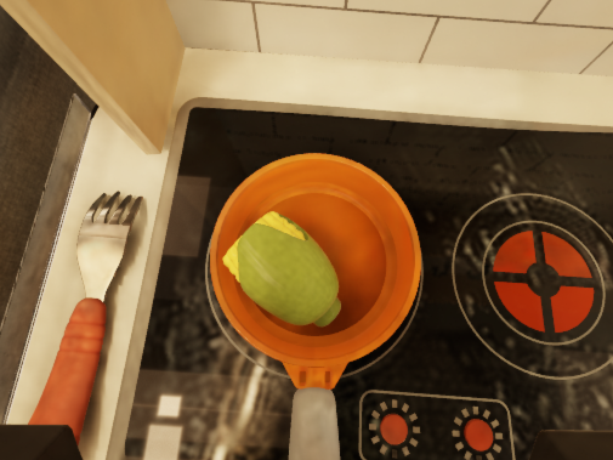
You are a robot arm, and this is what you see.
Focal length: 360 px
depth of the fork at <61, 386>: 15.9 centimetres
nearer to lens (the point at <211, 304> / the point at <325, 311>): the point at <325, 311>
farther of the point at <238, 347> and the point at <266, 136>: the point at <266, 136>
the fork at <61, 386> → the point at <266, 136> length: 14.8 centimetres
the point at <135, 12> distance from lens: 15.5 centimetres
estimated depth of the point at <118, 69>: 14.9 centimetres
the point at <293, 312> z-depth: 14.3 centimetres
